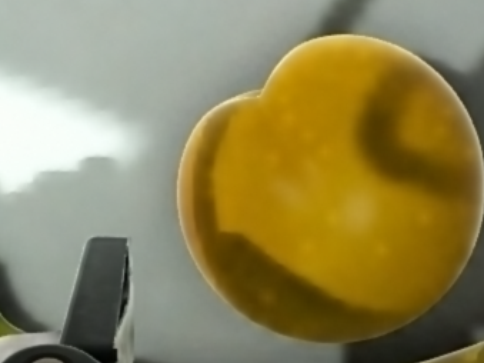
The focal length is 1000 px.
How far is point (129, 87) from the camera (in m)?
0.23
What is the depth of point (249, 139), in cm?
18.4
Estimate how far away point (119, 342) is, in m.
0.12
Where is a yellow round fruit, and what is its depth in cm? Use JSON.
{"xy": [284, 207], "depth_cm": 17.8}
